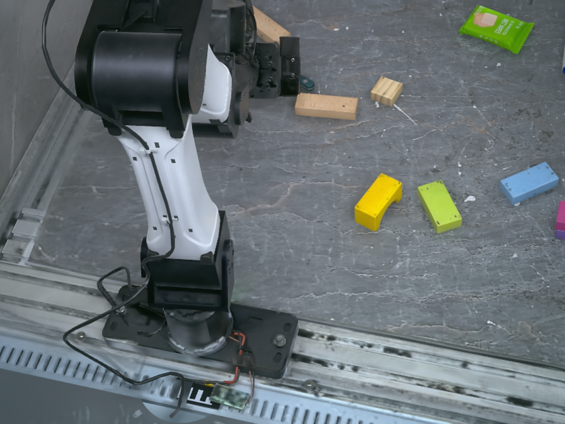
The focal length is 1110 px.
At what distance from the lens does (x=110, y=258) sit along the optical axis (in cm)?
126.2

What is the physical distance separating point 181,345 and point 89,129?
0.362 meters

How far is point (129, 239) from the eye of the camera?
1276mm

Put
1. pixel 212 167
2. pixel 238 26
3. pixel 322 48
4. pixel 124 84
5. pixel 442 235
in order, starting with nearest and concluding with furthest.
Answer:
1. pixel 124 84
2. pixel 238 26
3. pixel 442 235
4. pixel 212 167
5. pixel 322 48

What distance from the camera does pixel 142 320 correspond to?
1.182m

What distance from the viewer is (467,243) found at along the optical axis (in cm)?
123.8

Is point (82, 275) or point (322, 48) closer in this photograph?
point (82, 275)

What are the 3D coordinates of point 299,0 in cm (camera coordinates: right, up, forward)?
(2.3, 28.6, 149.7)

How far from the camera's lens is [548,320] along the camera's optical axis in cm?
117.1

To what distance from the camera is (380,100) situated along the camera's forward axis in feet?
4.494

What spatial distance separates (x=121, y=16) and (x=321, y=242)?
1.469ft

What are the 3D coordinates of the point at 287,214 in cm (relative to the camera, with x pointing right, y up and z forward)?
(0.6, -0.3, 128.0)

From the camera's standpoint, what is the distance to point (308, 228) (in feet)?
4.154

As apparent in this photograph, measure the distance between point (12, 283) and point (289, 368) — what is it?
33.6 cm

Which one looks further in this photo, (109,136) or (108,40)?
(109,136)

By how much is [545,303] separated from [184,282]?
0.391m

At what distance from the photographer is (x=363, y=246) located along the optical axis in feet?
4.087
